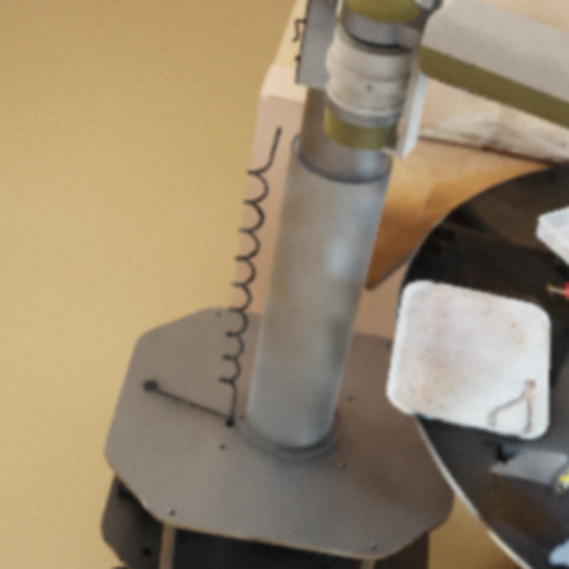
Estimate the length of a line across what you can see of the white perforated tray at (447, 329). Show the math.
Actual size: about 23.6 cm
Edge pixels: (394, 343), (548, 374)
Apparent size = sqrt((548 - 394)^2 + (374 - 343)^2) = 157 px
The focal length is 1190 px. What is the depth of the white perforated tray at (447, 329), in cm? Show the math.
Depth = focal length * actual size / apparent size = 1190 * 23.6 / 157 = 178.9 cm
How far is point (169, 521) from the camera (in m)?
1.982
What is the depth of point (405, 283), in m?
1.887
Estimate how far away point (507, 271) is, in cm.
196.2
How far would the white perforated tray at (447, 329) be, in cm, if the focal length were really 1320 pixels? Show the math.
Depth = focal length * actual size / apparent size = 1320 * 23.6 / 157 = 198.4 cm
